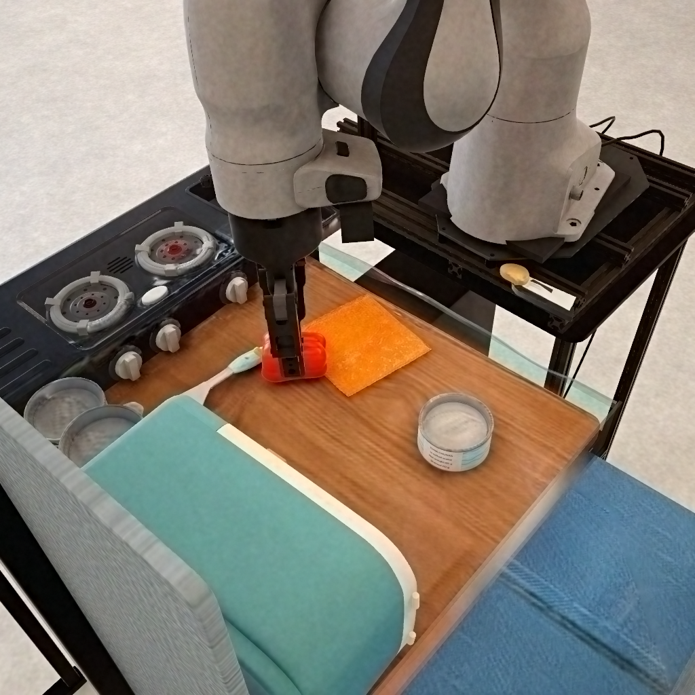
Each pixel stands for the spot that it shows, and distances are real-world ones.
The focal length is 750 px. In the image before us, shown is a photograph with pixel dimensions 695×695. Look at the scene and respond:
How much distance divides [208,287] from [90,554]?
46.8 cm

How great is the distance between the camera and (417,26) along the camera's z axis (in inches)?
17.83

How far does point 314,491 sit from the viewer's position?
466 millimetres

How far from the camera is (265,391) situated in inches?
28.58

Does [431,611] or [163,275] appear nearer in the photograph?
[431,611]

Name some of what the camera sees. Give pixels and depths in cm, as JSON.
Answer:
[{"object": "toy slotted spatula", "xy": [200, 396], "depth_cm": 70.9}, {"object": "orange cloth", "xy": [370, 333], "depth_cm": 77.4}, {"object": "tuna fish can", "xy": [453, 423], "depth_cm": 66.1}, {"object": "stove knob", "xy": [170, 339], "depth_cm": 74.9}]

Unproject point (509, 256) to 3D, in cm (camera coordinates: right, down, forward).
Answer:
(18.1, -10.1, 83.4)

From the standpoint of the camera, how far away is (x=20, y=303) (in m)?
0.764

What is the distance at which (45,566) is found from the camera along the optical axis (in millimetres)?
477

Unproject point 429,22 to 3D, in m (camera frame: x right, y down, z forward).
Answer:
(0.049, -0.197, 0.452)

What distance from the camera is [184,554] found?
436mm

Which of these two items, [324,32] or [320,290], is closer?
[324,32]

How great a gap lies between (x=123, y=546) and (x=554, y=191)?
2.140 feet

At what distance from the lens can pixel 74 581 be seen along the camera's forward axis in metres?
0.454

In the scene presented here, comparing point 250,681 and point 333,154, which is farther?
point 333,154

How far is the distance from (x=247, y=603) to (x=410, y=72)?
12.97 inches

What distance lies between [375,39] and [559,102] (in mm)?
326

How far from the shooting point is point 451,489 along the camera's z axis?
0.642m
